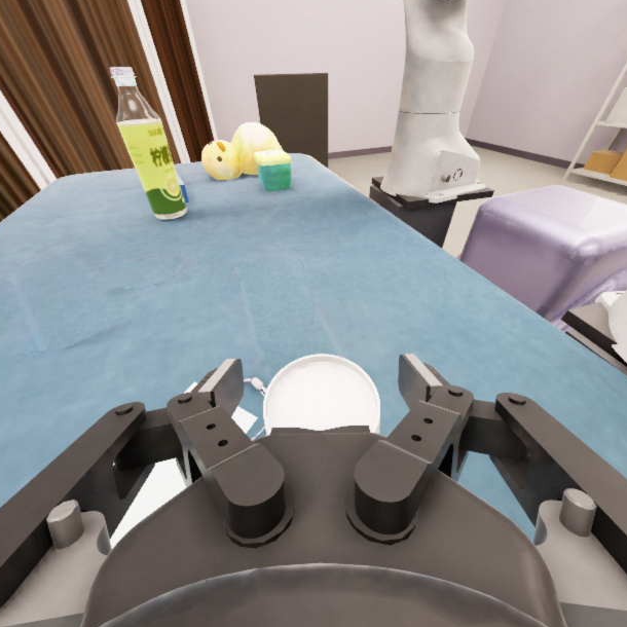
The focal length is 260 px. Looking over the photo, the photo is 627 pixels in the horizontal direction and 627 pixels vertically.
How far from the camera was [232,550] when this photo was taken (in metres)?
0.051

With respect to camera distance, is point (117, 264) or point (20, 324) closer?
point (20, 324)

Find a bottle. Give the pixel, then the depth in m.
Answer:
(169, 200), 0.479 m

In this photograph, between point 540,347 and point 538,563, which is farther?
point 540,347

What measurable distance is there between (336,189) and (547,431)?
24.42 inches

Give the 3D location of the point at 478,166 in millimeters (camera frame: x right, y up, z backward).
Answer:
(344, 308, -529)

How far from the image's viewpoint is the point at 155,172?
0.442 metres

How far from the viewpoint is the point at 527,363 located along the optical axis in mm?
239

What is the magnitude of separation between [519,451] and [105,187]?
89.6 centimetres

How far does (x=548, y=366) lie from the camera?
0.773 feet

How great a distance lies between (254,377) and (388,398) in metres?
0.118

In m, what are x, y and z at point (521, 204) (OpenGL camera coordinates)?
(0.356, 0.189, -0.435)

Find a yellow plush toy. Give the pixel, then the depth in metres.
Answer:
[257,139], 0.642 metres

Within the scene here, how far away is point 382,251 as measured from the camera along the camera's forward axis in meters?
0.395

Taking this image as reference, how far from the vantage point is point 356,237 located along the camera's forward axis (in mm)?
429

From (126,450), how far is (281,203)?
1.769 feet

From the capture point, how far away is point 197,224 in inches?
19.16

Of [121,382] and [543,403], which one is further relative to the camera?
[121,382]

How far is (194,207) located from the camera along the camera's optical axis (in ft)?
1.806
